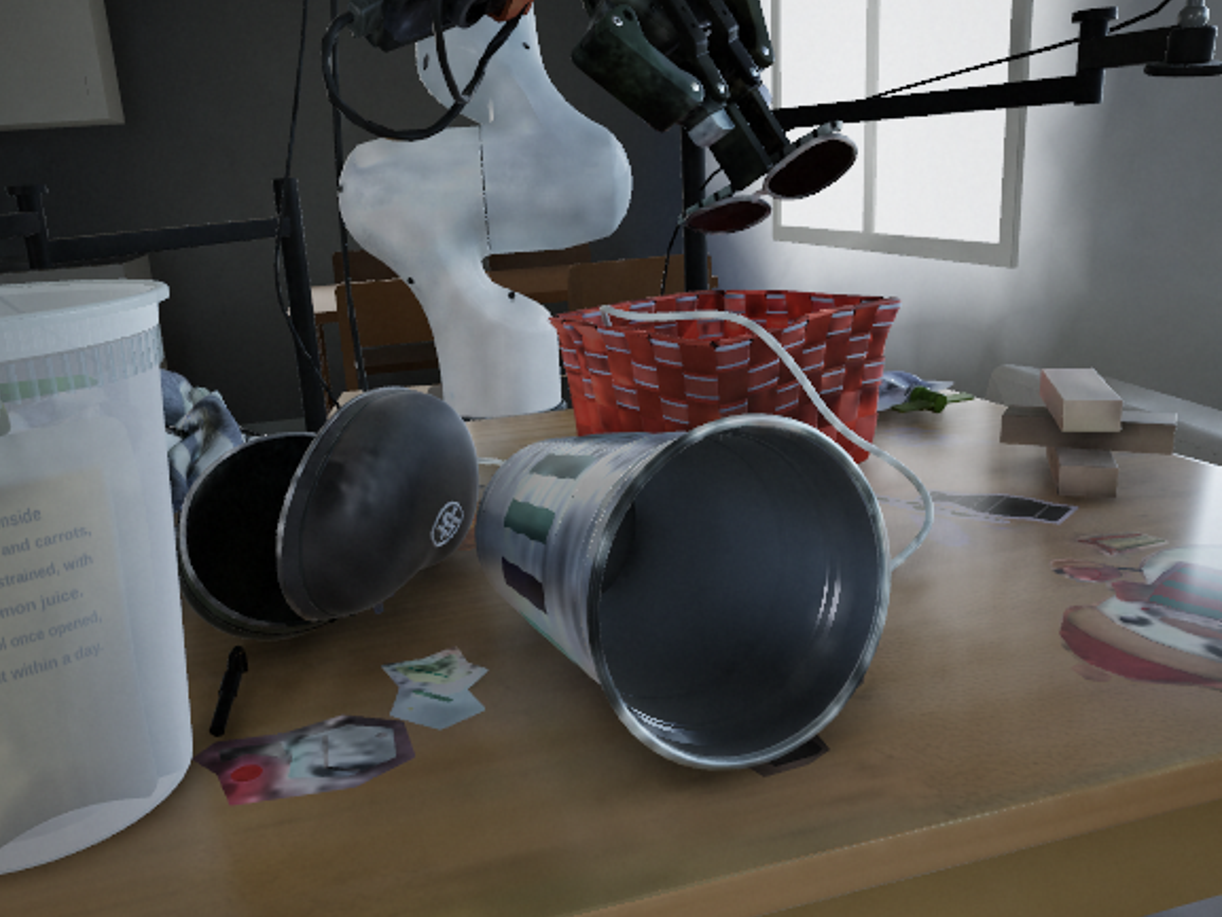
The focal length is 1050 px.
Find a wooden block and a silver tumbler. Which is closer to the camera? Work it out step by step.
Wooden block: pixel (1068, 399), depth ≈ 48.3 cm
Silver tumbler: pixel (738, 570), depth ≈ 35.2 cm
Compare the depths: 35.2 < 48.3
Closer to the camera: silver tumbler
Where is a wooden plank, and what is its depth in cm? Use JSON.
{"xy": [1026, 430], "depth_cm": 51.9}
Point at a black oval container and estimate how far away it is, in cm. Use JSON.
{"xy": [409, 500], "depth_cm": 37.9}
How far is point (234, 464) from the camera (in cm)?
42.8
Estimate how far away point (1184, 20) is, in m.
0.84
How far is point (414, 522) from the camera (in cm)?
38.3
